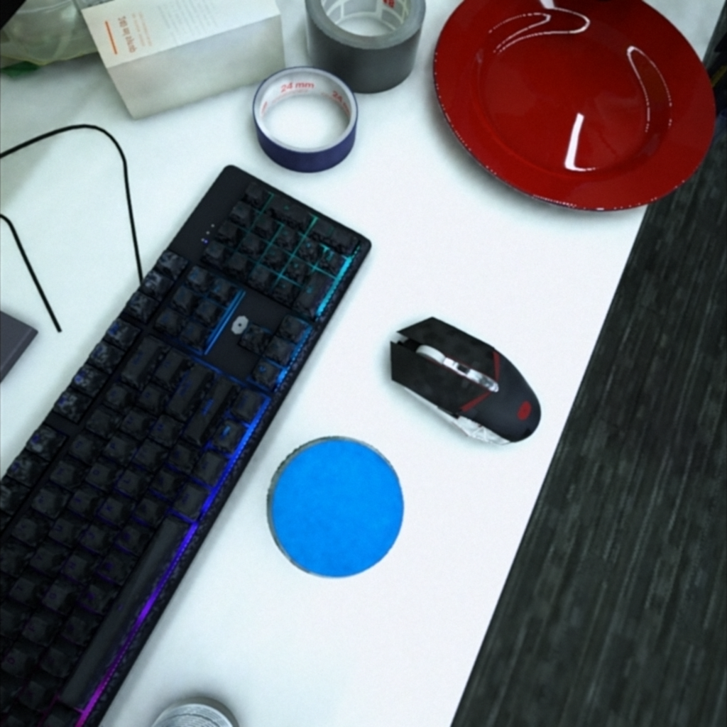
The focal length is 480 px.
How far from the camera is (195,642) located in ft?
1.03

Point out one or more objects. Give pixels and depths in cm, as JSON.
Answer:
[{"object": "black lit keyboard", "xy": [182, 348], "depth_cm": 34.4}, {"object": "blue tape roll", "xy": [277, 86], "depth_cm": 41.3}, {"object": "red plate", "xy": [561, 143], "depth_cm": 44.0}]

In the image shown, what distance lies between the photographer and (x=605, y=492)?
1103 mm

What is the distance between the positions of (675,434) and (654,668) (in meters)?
0.51

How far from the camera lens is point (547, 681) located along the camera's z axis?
99.0cm

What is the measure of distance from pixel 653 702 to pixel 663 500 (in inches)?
16.20

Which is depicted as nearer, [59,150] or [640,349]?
[59,150]

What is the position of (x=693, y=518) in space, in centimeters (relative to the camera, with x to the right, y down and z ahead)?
(75.5, 35.4, 110.5)

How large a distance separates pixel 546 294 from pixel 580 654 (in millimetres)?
948

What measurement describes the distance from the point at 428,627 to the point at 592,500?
2.986 ft

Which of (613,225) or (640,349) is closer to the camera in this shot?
(613,225)

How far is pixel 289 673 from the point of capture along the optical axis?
12.41 inches

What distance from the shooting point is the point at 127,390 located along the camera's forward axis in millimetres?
323

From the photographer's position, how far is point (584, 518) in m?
1.08

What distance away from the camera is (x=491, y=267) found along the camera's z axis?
0.41 metres

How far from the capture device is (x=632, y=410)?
3.808 ft

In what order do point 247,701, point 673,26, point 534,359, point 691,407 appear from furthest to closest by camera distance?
point 691,407, point 673,26, point 534,359, point 247,701

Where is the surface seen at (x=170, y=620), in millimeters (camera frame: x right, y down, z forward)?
(-126, 169, 317)
